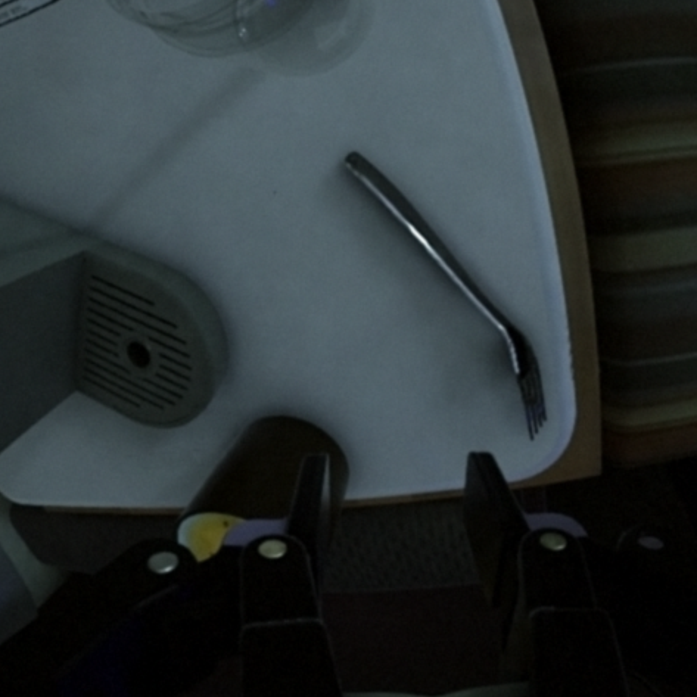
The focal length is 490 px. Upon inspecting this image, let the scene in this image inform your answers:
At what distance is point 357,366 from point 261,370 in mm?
63

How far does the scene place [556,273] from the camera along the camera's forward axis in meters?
0.247

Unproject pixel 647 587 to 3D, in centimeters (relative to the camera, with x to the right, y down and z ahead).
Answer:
(5.3, 4.2, 6.9)

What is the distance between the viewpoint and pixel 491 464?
0.370 ft

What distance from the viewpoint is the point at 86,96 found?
0.254 metres

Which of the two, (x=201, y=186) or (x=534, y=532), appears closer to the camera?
(x=534, y=532)

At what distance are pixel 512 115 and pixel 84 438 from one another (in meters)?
0.399

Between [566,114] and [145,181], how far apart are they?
0.880 feet

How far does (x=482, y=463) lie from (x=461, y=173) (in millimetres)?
170

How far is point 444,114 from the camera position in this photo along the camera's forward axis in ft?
0.733

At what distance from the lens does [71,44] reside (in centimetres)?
24.0

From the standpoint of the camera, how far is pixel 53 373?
285mm

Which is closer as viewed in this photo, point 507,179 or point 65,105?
point 507,179

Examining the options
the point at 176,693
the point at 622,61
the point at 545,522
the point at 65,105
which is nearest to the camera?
the point at 176,693

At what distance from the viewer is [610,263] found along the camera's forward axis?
0.295m

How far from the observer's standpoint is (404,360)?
285 millimetres

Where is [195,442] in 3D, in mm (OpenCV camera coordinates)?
(-114, 70, 348)
